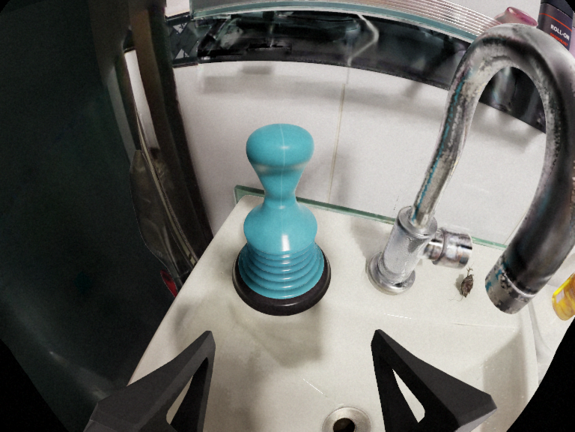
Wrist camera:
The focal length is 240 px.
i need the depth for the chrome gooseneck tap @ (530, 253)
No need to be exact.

4 centimeters.

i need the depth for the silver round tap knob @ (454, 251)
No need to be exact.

17 centimeters.

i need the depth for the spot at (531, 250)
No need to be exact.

4 centimeters.

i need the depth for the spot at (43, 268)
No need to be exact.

23 centimeters.

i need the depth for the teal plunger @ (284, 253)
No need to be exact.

17 centimeters.

